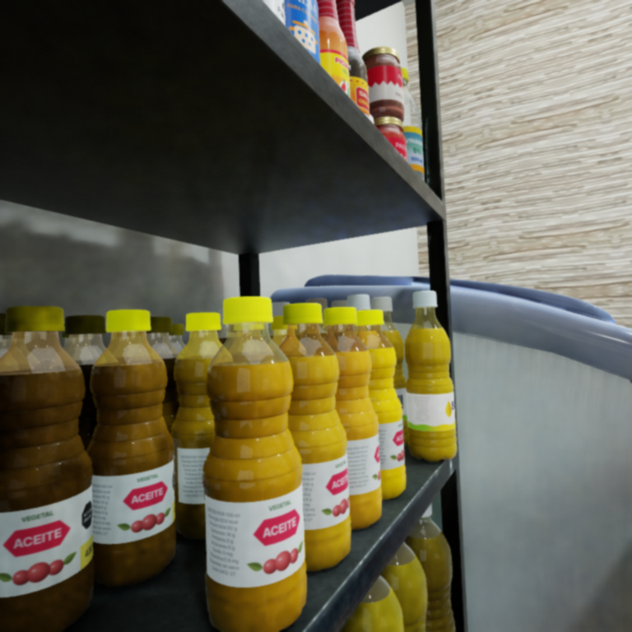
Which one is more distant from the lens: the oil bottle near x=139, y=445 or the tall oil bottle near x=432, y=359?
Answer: the tall oil bottle
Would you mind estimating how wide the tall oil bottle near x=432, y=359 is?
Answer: 6.1cm
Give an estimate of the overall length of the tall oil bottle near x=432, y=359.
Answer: 20.2cm
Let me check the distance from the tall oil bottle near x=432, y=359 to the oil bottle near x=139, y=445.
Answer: 37.3cm
